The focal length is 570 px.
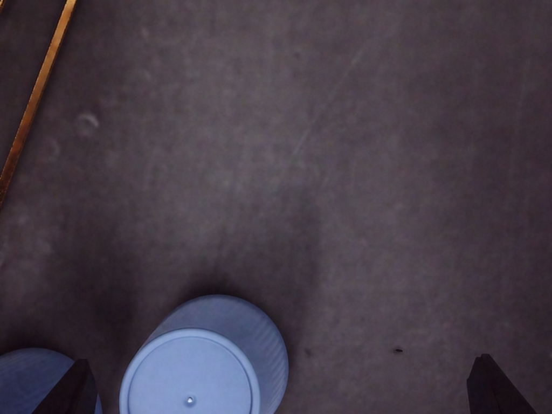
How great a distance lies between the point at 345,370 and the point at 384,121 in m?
0.153

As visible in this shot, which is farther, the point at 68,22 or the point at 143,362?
the point at 68,22

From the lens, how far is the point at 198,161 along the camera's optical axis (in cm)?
35.3

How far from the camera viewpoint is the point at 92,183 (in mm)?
350

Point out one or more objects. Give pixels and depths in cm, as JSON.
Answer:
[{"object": "gold wire cup rack", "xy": [21, 133], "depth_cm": 35.2}]

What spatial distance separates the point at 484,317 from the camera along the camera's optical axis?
0.339 m

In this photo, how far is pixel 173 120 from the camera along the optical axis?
35.7cm

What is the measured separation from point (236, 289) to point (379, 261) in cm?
8.7

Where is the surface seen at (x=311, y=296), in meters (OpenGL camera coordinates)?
(0.021, -0.053, -0.340)

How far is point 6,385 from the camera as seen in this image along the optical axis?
26.8 centimetres

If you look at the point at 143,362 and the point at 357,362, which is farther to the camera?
the point at 357,362

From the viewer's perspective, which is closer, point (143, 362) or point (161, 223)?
point (143, 362)

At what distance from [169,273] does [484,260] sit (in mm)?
190

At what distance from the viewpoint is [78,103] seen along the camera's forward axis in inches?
14.10

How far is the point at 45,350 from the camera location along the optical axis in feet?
1.089

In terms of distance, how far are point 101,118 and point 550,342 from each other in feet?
0.994

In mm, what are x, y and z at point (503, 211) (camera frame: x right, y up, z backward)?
(139, -3, -349)

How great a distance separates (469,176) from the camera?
0.352 m
